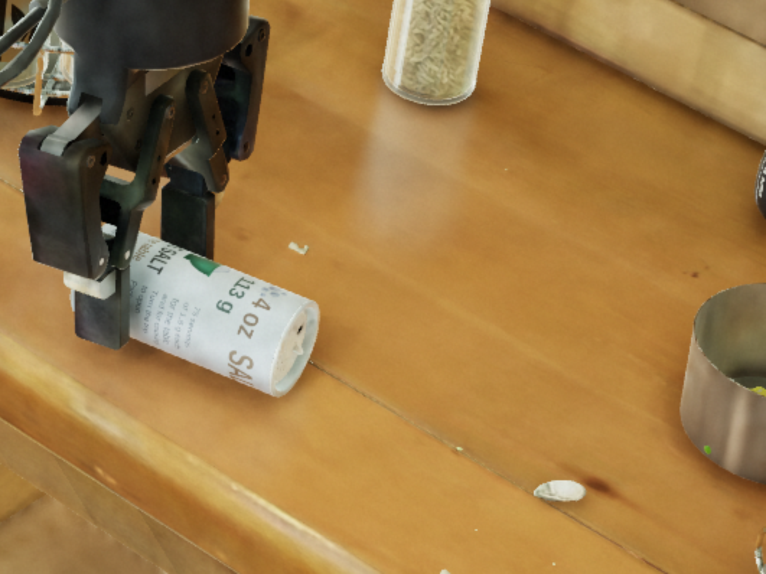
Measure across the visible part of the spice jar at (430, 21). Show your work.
Physical size ~ 4.3 cm
Opposite edges: (390, 15), (484, 29)
Size in the image = sqrt((484 - 390)**2 + (29 - 15)**2) = 95 px
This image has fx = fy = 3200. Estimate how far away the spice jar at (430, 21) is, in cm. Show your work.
Depth = focal length * physical size / size in the image = 3200 * 4.3 / 95 = 144.8 cm
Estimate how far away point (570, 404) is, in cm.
127.4
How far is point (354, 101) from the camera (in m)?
1.446
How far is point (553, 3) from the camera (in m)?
1.507
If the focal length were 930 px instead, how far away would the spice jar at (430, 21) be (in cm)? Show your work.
Depth = focal length * physical size / size in the image = 930 * 4.3 / 95 = 42.1 cm
